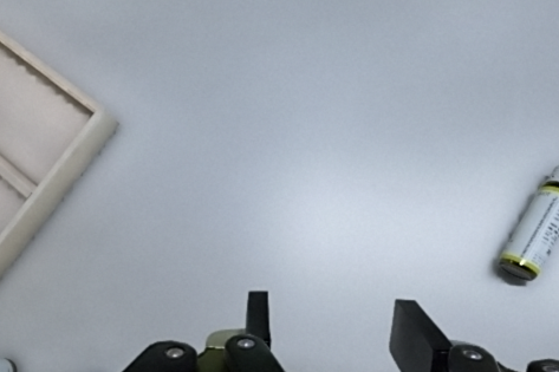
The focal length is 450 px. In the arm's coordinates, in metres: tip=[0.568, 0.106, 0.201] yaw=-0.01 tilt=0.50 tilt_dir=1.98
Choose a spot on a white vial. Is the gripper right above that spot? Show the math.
White vial: pixel (545, 204)
Going straight down, the gripper lands at: (336, 319)
Offset right in the picture ≈ 0.131 m
Offset up in the picture ≈ 0.077 m
Picture right, in the arm's axes = (cos(yaw), sin(yaw)) = (cos(-0.01), sin(-0.01)) = (1.000, -0.010)
Picture up, in the arm's axes = (-sin(yaw), cos(yaw)) = (0.010, 1.000)
Move = offset right × picture right + offset up × picture up = 0.131 × (1.000, -0.010) + 0.077 × (0.010, 1.000) = (0.132, 0.076) m
New position = tip + move = (0.568, 0.106) + (0.132, 0.076) = (0.700, 0.182) m
Distance to move = √(0.132² + 0.076²) = 0.152 m
Lined up (within 0.02 m)? 0.152 ≥ 0.02, so no
